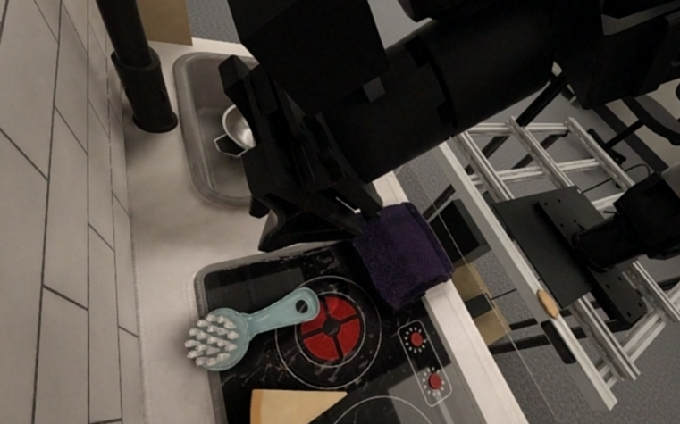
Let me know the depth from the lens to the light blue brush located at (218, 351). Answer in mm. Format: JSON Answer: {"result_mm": 194}
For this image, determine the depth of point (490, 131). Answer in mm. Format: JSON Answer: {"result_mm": 546}
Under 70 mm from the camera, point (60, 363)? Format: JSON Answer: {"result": false}
